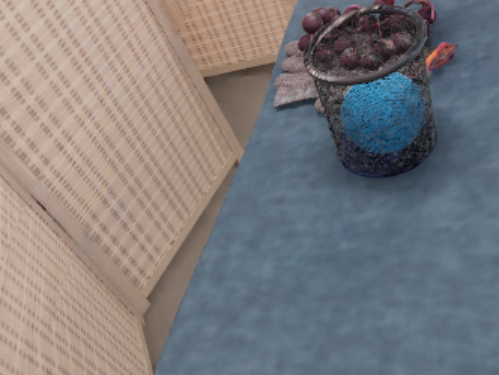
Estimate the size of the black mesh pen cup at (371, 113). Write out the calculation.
Physical size ≈ 12.9 cm
Edges: (361, 7), (378, 177)
Size in the image = √((378 - 361)² + (177 - 7)²) = 171 px
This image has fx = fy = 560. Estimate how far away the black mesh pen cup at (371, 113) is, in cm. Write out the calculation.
Depth = focal length · physical size / size in the image = 560 · 12.9 / 171 = 42.2 cm
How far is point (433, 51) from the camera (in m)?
0.486
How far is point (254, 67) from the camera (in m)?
1.950
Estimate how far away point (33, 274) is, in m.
0.942
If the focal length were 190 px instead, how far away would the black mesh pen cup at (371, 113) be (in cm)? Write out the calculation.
Depth = focal length · physical size / size in the image = 190 · 12.9 / 171 = 14.3 cm
